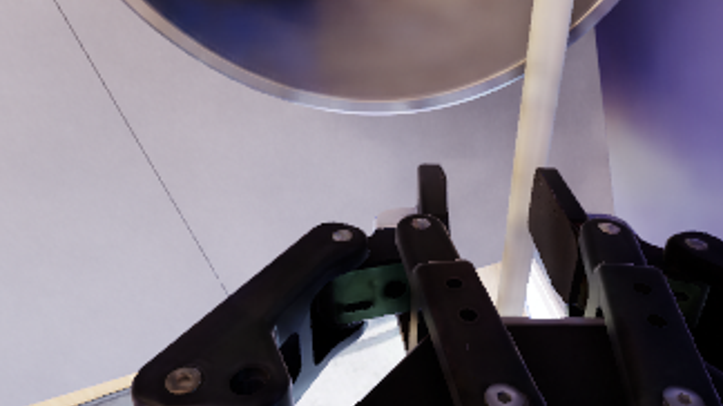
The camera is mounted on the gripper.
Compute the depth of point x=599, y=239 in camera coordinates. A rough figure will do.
12 cm
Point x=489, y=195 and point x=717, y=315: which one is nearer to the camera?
Point x=717, y=315
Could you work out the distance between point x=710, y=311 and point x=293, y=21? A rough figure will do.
17 cm
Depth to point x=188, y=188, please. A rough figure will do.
27 cm
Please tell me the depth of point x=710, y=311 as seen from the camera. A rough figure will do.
12 cm
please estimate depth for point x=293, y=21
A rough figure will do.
20 cm
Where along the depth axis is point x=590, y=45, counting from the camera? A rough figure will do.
24 cm
